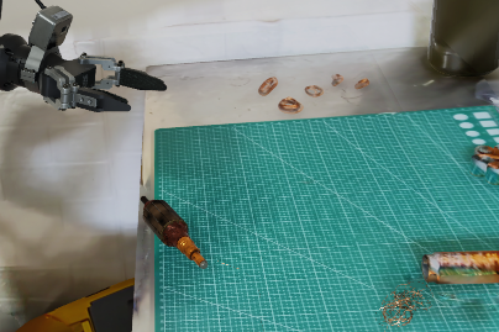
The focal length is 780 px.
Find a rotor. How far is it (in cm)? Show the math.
Pixel: (163, 220)
Edges: (163, 242), (185, 221)
Size in the image = sqrt((185 - 163)**2 + (242 - 221)**2) = 30 px
Real size ~ 3.2 cm
Distance from the camera = focal length * real size / size in the image = 780 * 3.2 / 30 = 83.2 cm
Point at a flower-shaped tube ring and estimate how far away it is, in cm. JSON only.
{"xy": [489, 164], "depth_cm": 88.0}
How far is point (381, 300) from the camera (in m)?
0.72
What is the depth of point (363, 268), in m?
0.77
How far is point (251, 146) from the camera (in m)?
1.00
